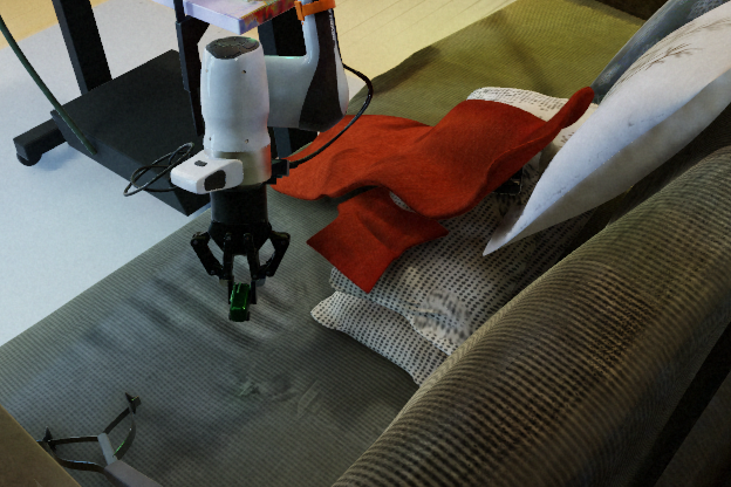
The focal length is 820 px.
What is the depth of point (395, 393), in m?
1.10
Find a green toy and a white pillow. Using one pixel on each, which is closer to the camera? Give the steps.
Green toy: pixel (239, 292), depth ≈ 113.0 cm
White pillow: pixel (656, 93), depth ≈ 83.1 cm
Compare the depths: 83.1 < 113.0
Answer: white pillow
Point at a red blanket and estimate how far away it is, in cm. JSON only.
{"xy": [374, 224], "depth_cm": 114.1}
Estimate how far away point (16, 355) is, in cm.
119.5
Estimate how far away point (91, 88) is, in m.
2.40
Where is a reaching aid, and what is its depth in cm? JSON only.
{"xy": [113, 473], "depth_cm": 84.7}
